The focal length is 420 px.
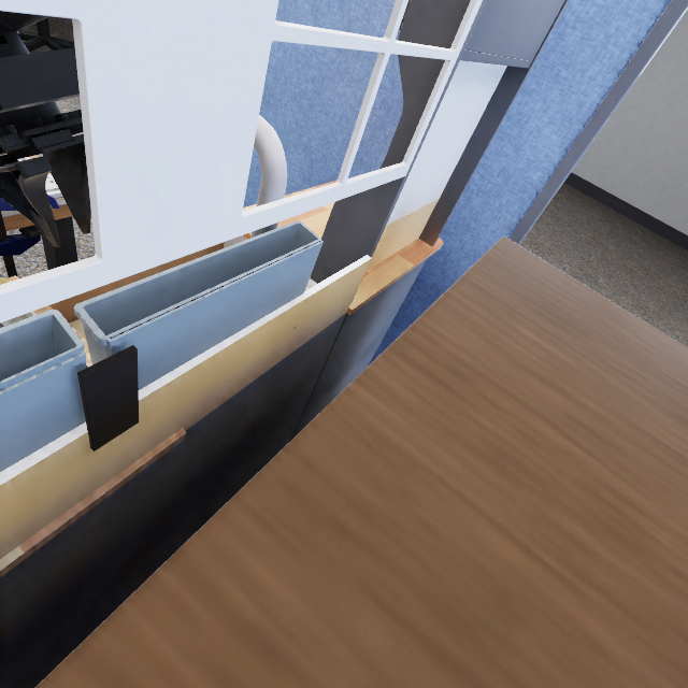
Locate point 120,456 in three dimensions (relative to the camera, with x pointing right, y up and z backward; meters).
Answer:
(-0.192, -0.097, -0.358)

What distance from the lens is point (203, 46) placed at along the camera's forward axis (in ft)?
0.640

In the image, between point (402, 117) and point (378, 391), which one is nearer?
point (378, 391)

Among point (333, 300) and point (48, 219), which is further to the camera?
point (333, 300)

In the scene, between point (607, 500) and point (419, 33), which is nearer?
point (607, 500)

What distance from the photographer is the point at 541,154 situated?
786 millimetres

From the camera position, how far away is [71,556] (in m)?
0.404

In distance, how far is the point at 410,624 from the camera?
0.230 meters

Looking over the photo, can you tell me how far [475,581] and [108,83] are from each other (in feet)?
1.061

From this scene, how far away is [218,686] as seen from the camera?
18.7 centimetres

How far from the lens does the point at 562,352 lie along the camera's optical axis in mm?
480

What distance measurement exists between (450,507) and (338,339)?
1.506ft

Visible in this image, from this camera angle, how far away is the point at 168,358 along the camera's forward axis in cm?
33.7

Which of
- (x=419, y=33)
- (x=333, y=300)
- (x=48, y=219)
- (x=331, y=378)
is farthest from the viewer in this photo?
(x=331, y=378)

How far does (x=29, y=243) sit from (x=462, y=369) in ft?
2.016

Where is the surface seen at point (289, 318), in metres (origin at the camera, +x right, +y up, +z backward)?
(-0.062, 0.029, -0.478)

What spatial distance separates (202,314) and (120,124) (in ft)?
0.559

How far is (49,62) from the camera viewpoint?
269 mm

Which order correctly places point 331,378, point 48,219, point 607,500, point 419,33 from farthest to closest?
point 331,378, point 419,33, point 48,219, point 607,500

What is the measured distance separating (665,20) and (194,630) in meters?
0.930

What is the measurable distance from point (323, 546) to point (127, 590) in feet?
1.805

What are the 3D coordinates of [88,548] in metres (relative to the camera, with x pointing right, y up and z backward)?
(-0.261, -0.209, -0.425)

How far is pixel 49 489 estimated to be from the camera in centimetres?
30.3
